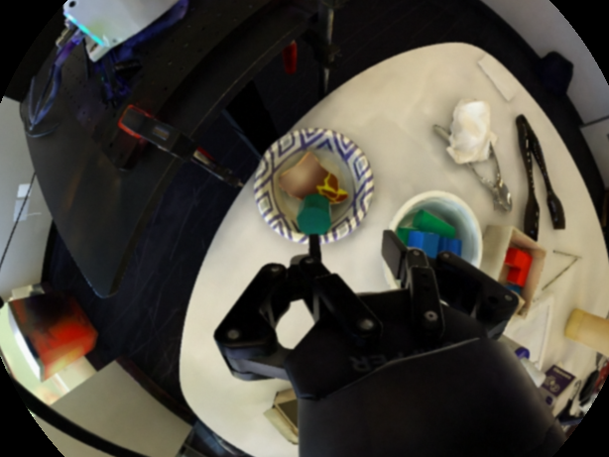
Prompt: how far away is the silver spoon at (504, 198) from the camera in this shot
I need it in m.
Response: Around 0.301 m.

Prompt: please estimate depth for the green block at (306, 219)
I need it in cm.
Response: The depth is 26.6 cm.

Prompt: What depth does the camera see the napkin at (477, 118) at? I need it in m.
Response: 0.263 m from the camera.

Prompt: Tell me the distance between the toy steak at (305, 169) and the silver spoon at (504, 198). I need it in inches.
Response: Best guess: 14.1 in.

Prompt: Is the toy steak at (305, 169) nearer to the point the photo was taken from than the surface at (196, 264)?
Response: yes

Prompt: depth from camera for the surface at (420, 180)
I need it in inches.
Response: 12.3 in from the camera.

